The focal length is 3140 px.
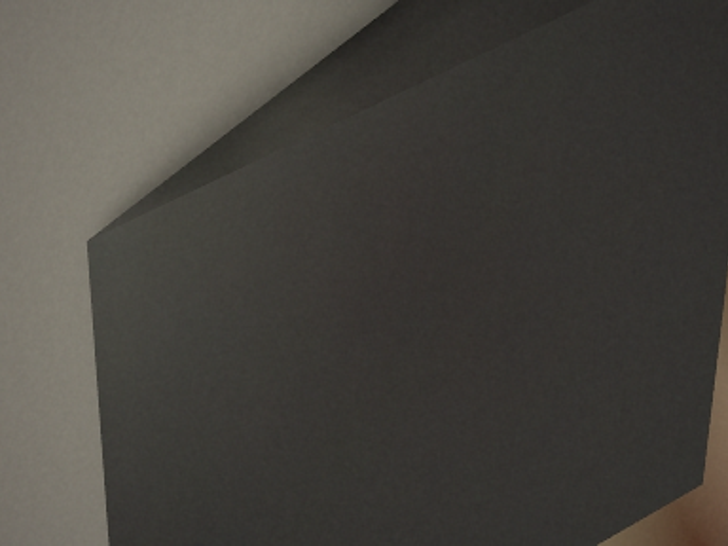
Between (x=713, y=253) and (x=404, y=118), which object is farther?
(x=713, y=253)

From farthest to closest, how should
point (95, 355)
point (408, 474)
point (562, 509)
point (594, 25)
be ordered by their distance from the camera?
1. point (562, 509)
2. point (408, 474)
3. point (594, 25)
4. point (95, 355)

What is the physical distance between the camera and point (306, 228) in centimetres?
109.7

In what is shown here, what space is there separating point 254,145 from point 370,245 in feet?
0.260

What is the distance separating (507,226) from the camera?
3.841 ft

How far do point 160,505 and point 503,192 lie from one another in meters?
0.170

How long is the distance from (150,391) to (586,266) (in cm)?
20.8

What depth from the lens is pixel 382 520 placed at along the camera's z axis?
1.230 metres

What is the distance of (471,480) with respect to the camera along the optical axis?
4.113 feet

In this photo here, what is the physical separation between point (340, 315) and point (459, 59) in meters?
0.107

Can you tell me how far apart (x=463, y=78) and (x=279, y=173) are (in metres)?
0.080

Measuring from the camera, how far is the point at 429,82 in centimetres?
109.3

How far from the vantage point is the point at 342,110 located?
107.9cm

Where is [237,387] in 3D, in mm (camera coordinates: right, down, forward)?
(-45, 41, 1124)

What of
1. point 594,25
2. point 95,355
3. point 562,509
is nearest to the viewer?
point 95,355

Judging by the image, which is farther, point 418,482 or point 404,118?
point 418,482

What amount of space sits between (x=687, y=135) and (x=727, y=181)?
0.044 metres

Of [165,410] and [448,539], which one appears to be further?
[448,539]

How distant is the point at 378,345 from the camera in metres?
1.163

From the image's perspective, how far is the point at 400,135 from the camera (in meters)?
1.100

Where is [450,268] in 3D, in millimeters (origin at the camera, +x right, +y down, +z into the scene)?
(32, -2, 1163)

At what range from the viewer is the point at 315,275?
3.660 feet

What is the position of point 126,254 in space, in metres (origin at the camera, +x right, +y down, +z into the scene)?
(-0.079, -0.006, 1.045)
